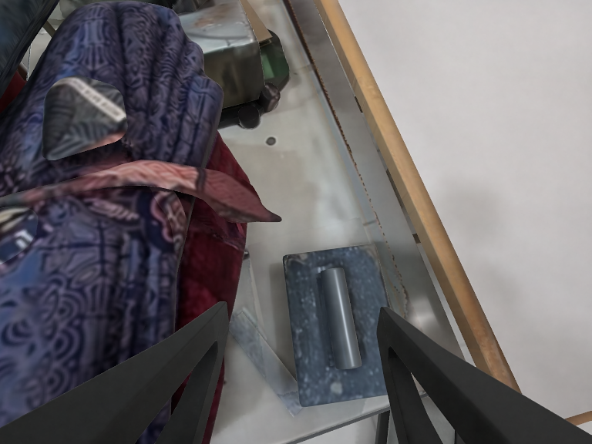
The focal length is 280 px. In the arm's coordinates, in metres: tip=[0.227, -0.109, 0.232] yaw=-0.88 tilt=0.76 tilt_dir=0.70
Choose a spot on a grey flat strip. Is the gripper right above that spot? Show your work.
Grey flat strip: pixel (286, 388)
Where the gripper would land: (301, 319)
Offset right in the picture ≈ -0.013 m
Offset up in the picture ≈ -0.067 m
Picture right, in the arm's axes = (cos(yaw), sin(yaw)) = (cos(-0.88), sin(-0.88)) = (0.637, -0.771)
Picture up, in the arm's axes = (-sin(yaw), cos(yaw)) = (0.771, 0.637)
Move = offset right × picture right + offset up × picture up = -0.013 × (0.637, -0.771) + (-0.067) × (0.771, 0.637) = (-0.060, -0.033) m
Goal = tip + move = (0.227, -0.109) + (-0.060, -0.033) = (0.167, -0.142) m
Distance to move = √((-0.060)² + (-0.033)²) = 0.068 m
Lined up (within 0.02 m)? 0.068 ≥ 0.02, so no
